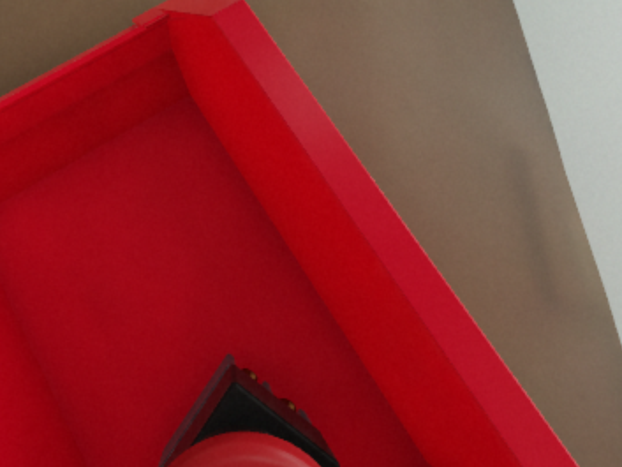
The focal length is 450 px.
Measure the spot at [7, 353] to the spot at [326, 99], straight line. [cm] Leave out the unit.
13.7
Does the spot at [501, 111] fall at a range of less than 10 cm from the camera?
No
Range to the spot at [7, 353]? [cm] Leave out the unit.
12.6
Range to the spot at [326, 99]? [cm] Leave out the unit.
17.0
